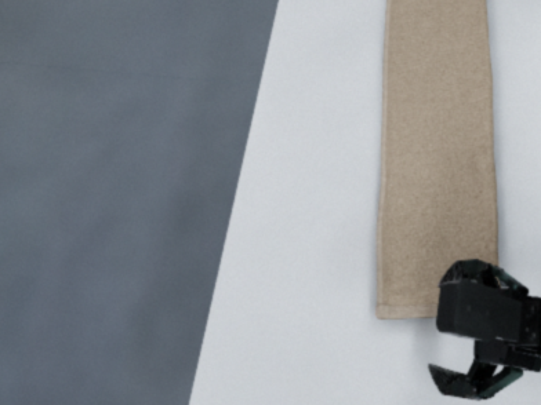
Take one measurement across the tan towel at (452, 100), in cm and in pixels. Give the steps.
Physical size ≈ 17.0 cm
Opposite edges: (382, 100), (492, 100)
Size in pixels = 492 - 382 = 110 px
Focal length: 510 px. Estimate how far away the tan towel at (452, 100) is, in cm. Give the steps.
Depth = focal length * physical size / size in pixels = 510 * 17.0 / 110 = 78.8 cm
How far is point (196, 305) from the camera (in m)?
1.536
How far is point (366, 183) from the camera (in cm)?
77.5
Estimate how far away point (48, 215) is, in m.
1.699
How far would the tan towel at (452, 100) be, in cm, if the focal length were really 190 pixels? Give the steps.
Depth = focal length * physical size / size in pixels = 190 * 17.0 / 110 = 29.4 cm
